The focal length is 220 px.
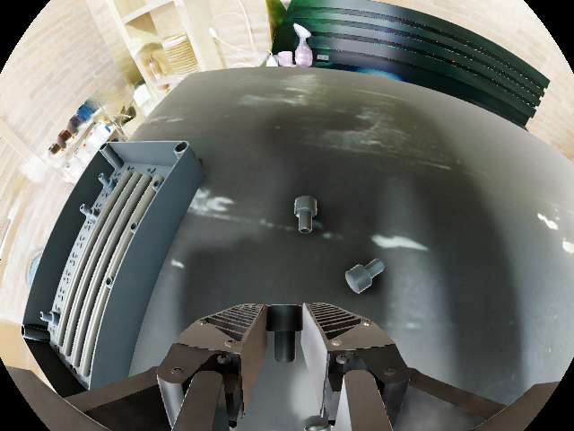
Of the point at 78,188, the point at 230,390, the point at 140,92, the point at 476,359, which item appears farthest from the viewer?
the point at 140,92

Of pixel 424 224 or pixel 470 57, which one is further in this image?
pixel 470 57

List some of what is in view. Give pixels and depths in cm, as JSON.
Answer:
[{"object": "black stepped cylinder", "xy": [286, 339], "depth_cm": 10.0}, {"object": "pink plastic bottle", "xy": [304, 61], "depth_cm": 89.0}]

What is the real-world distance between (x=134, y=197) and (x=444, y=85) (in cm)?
135.4

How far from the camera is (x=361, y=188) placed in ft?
0.730

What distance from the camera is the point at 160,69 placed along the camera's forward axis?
102.6cm

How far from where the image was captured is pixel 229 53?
1.100 meters

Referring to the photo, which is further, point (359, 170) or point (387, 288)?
point (359, 170)

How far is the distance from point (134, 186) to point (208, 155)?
111 mm

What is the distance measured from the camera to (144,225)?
0.554 ft

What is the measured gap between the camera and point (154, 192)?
232 mm

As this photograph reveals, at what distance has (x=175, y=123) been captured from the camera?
1.036ft

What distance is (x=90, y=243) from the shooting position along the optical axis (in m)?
0.200

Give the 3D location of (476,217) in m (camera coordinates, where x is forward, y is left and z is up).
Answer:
(0.192, -0.223, -0.003)

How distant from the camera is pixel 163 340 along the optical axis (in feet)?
0.523

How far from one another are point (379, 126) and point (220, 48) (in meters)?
1.312

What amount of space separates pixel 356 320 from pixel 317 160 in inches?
7.72

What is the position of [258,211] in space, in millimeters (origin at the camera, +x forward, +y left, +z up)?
(218, 28, 4)
